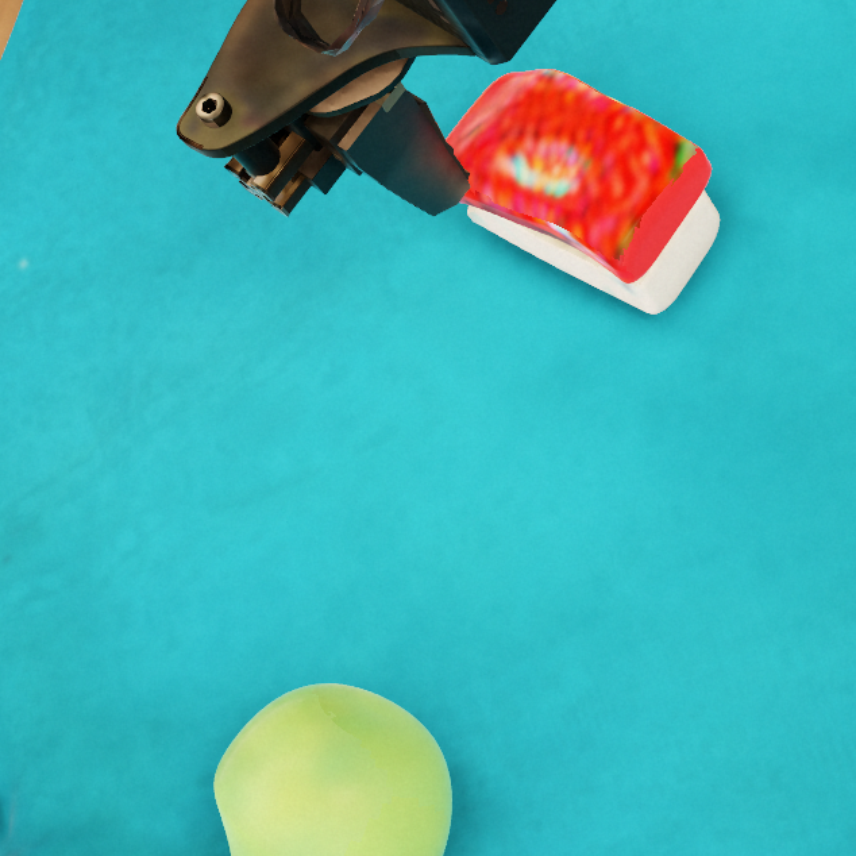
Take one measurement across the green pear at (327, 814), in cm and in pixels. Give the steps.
Physical size ≈ 4.0 cm
Endpoints: (222, 822), (452, 806)
Apparent size = √((452 − 222)² + (822 − 806)²) = 231 px
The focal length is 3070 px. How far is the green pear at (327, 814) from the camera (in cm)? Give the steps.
Distance = focal length × physical size ÷ apparent size = 3070 × 4.0 ÷ 231 = 53.2 cm
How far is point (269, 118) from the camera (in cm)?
49.8
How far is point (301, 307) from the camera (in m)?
0.614
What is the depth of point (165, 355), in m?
0.618
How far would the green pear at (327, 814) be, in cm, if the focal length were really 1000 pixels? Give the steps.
Distance = focal length × physical size ÷ apparent size = 1000 × 4.0 ÷ 231 = 17.3 cm
